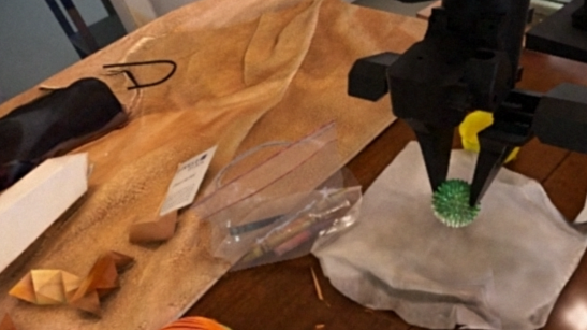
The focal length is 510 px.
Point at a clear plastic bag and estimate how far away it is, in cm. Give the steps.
Pixel: (275, 204)
Opposite edges: (211, 228), (351, 172)
Size in pixels = sqrt((351 - 211)^2 + (228 - 172)^2) = 151 px
Physical size ≈ 14.2 cm
Depth = focal length * physical size / size in pixels = 510 * 14.2 / 151 = 48.0 cm
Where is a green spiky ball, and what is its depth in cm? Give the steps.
Pixel: (446, 203)
Opposite edges: (443, 182), (466, 225)
Size in pixels = sqrt((466 - 443)^2 + (225 - 182)^2) = 49 px
Physical size ≈ 3.8 cm
Depth = focal length * physical size / size in pixels = 510 * 3.8 / 49 = 39.6 cm
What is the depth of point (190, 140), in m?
0.617
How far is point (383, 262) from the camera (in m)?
0.411
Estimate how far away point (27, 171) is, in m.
0.654
